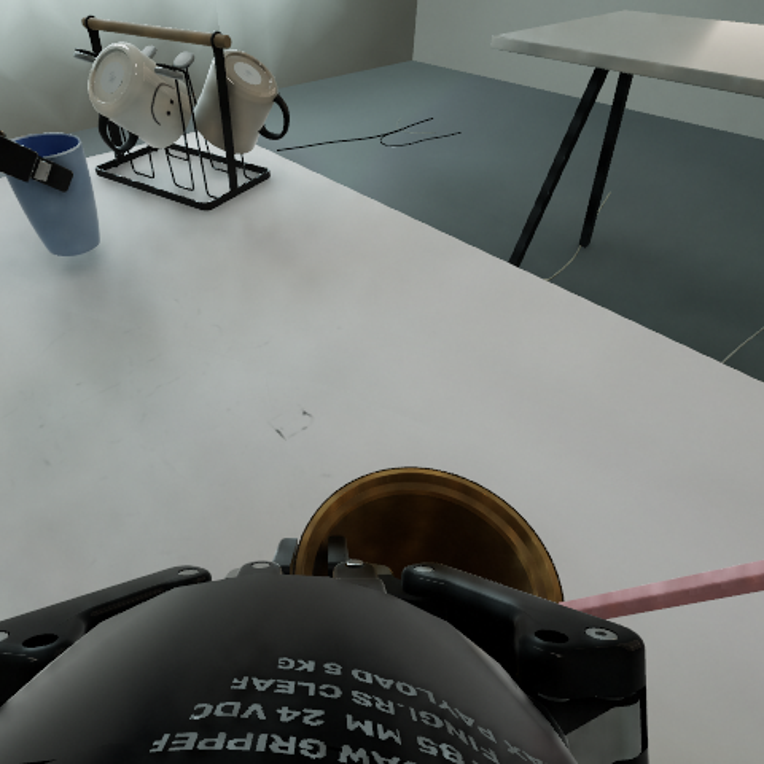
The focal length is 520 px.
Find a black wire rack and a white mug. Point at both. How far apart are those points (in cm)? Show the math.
Black wire rack: pixel (99, 24), depth ≈ 67.3 cm
White mug: pixel (249, 118), depth ≈ 66.8 cm
Offset across the image ≈ 23.1 cm
Depth offset = 67.3 − 66.8 = 0.5 cm
Straight-line distance = √(offset across the image² + depth offset²) = √(23.1² + 0.5²) = 23.1 cm
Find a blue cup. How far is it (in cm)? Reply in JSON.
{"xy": [45, 214], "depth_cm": 51.5}
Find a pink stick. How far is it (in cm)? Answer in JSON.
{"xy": [632, 600], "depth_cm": 12.8}
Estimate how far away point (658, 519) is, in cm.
33.2
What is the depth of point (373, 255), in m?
0.585
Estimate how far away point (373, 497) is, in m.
0.189
